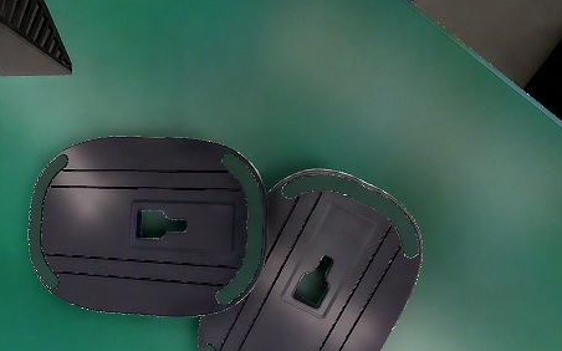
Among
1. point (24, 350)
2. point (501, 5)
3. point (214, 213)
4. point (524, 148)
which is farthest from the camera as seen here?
point (501, 5)

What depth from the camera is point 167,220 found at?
0.845ft

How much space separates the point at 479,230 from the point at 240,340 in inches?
5.55

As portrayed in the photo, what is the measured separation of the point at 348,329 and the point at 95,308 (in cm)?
12.3

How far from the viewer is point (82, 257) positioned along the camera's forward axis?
0.237 metres

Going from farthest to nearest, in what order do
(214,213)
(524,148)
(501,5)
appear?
(501,5) > (524,148) > (214,213)

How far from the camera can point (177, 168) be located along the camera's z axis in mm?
229

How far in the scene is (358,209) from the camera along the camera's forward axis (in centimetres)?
22.4

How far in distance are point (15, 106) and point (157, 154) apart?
0.093 metres

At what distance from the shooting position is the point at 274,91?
26.9 centimetres

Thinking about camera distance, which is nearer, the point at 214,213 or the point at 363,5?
the point at 214,213

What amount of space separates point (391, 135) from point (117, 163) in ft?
0.482

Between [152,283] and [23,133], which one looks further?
[23,133]

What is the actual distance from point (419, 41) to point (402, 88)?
0.096ft

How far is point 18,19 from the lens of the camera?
139 mm

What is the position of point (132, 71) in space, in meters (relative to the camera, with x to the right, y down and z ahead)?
(-0.082, -0.057, 0.264)

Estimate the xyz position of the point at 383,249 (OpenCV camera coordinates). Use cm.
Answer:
(4.7, 3.4, 22.7)

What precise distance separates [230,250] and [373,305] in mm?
73

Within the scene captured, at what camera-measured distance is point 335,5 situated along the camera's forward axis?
277 millimetres

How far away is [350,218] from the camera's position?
8.87 inches

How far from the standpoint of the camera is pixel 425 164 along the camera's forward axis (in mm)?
273

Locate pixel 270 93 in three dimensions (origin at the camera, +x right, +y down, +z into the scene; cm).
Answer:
(-0.6, -4.5, 26.9)
